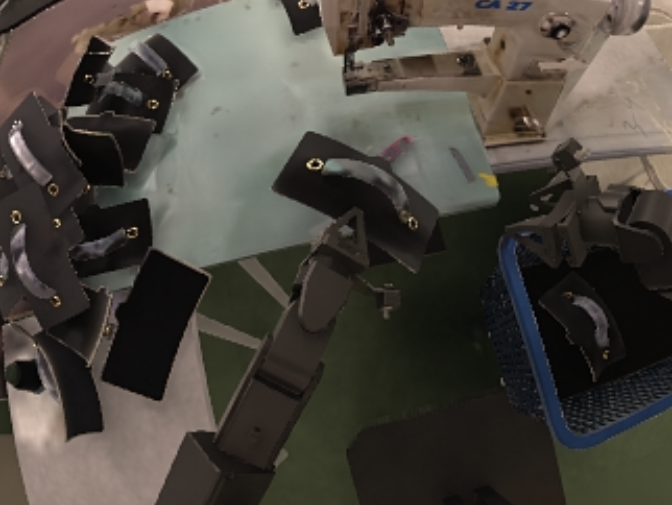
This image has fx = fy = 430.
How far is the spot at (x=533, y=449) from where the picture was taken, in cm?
approx. 105.7 cm
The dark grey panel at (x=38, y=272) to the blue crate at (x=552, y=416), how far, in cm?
approx. 96.1 cm
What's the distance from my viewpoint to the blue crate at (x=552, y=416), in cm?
approx. 63.4 cm
